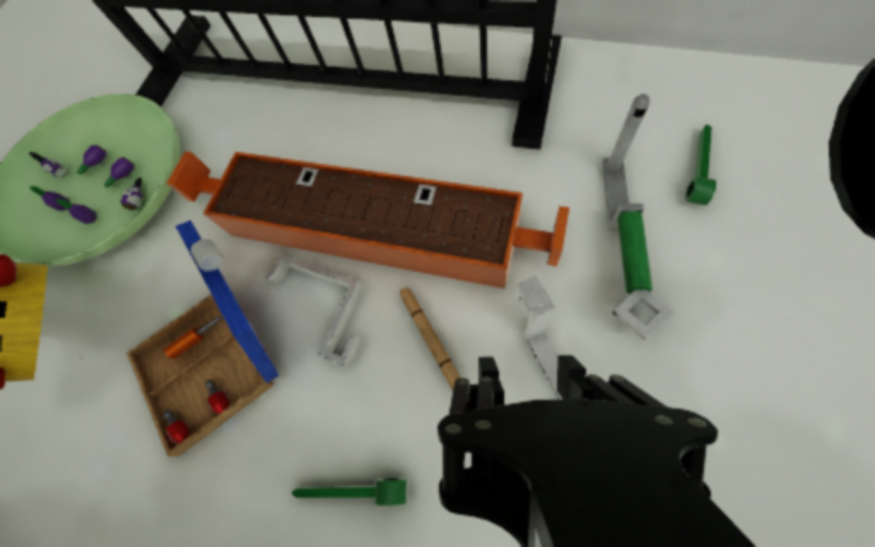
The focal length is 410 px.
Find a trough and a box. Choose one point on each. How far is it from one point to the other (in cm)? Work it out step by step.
Trough: pixel (417, 207), depth ≈ 31.7 cm
Box: pixel (187, 375), depth ≈ 32.4 cm
Difference in the image plane ≈ 22.7 cm
Depth difference = 32.4 - 31.7 = 0.7 cm
Straight-line distance = √(difference in the image plane² + depth difference²) = √(22.7² + 0.7²) = 22.7 cm
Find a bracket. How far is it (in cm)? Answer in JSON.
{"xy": [542, 305], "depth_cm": 24.6}
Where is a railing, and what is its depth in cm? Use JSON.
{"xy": [540, 62], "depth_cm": 32.9}
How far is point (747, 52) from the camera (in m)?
0.377
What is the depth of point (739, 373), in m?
0.277
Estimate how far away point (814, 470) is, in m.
0.251
